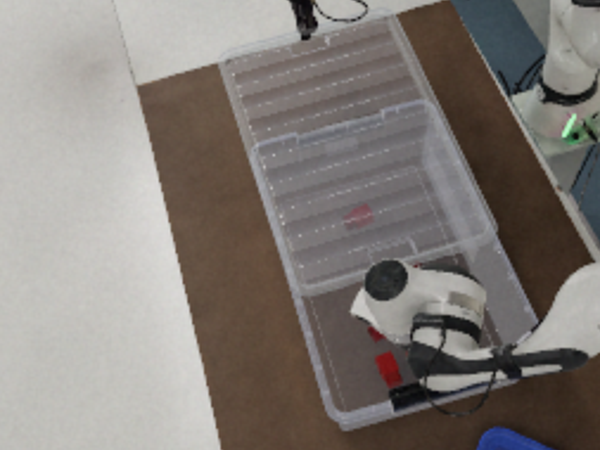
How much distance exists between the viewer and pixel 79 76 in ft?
6.512

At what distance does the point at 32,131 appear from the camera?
190.9 centimetres

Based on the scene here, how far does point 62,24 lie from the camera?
6.816 feet

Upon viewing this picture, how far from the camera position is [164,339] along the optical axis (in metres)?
1.626

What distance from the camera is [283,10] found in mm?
2052

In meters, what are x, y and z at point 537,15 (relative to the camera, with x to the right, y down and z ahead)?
(0.818, -0.730, 2.875)

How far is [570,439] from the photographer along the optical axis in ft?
4.875

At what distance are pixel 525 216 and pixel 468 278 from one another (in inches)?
20.85

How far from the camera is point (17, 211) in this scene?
1798 millimetres

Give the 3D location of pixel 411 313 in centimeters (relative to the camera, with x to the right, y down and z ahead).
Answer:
(16.7, 13.5, 126.3)

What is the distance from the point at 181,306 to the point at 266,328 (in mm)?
182

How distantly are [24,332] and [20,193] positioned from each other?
34.6 centimetres

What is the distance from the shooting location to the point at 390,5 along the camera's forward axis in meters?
2.036

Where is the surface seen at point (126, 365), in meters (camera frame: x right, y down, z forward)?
(-0.341, 0.276, 1.603)

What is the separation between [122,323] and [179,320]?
11.7 centimetres

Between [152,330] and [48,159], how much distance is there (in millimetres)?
513

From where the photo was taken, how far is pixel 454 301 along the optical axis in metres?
1.220
